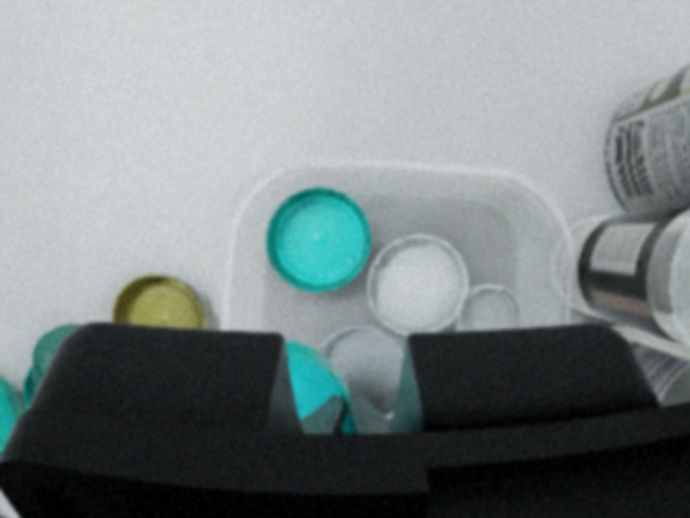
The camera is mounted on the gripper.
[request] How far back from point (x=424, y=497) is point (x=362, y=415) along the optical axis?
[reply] 0.086m.
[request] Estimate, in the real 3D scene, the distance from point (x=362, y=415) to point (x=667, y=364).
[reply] 0.120m.
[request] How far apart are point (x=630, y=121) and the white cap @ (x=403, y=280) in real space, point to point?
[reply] 0.114m.
